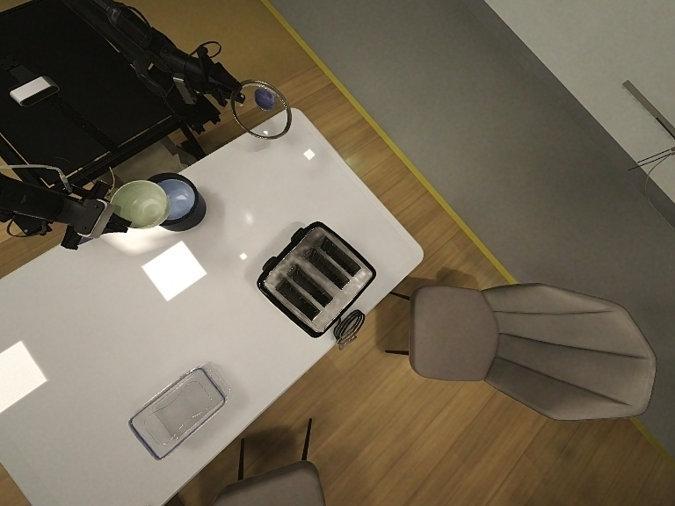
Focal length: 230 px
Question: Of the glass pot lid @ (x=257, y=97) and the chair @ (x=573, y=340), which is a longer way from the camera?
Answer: The chair

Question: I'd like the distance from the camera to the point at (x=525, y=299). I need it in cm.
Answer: About 97.0 cm

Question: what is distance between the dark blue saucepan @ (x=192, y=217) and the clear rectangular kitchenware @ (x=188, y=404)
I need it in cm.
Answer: About 51.0 cm

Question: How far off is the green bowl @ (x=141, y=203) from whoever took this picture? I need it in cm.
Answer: About 63.8 cm

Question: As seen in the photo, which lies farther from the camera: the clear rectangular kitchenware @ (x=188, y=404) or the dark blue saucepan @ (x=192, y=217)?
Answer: The dark blue saucepan

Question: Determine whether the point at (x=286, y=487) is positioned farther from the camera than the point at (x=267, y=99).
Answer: Yes

